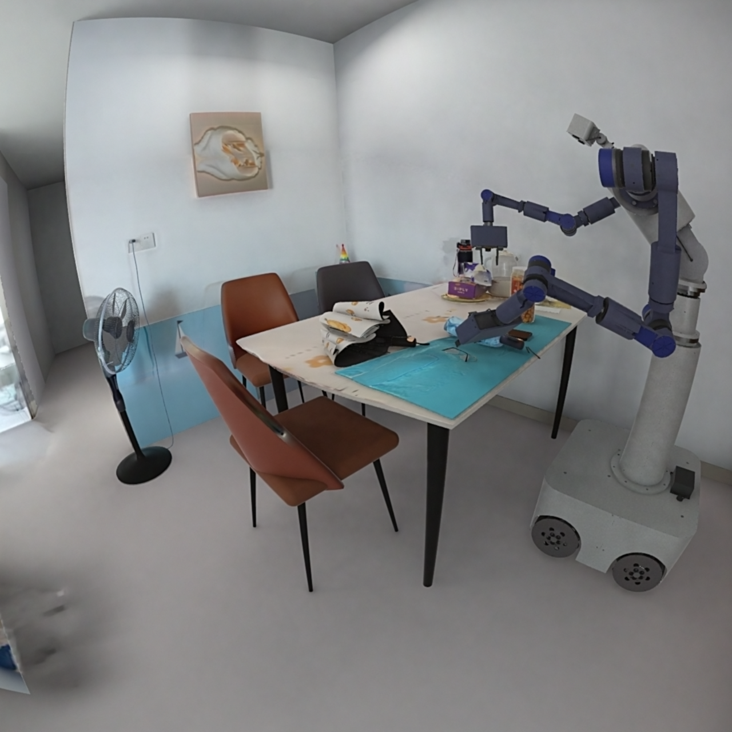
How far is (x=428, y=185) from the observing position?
1.995 metres

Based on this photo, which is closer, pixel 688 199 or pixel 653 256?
pixel 653 256

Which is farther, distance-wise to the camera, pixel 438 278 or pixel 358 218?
pixel 358 218

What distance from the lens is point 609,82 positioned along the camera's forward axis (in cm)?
101.2

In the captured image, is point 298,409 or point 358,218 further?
point 358,218

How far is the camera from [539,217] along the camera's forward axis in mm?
1195

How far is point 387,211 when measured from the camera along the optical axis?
2.305m

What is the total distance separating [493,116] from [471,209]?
572mm

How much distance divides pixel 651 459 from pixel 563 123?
5.081 ft

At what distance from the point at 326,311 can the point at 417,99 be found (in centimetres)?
148.8

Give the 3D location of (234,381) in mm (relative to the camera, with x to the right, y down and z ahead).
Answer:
(-288, 33, 744)

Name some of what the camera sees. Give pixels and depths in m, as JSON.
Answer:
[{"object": "purple box", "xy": [464, 290], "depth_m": 1.570}, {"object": "brown upholstered chair", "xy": [268, 444], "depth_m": 0.871}, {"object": "white duck print umbrella", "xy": [376, 333], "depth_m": 1.134}]

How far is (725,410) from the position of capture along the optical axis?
3.553 feet

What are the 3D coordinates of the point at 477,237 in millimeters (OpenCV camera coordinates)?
(445, -511, 1312)

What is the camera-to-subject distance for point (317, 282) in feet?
6.716

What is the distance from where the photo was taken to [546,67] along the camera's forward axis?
119.2 cm

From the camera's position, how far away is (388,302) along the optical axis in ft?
5.545

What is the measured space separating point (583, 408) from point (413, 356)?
1310 mm
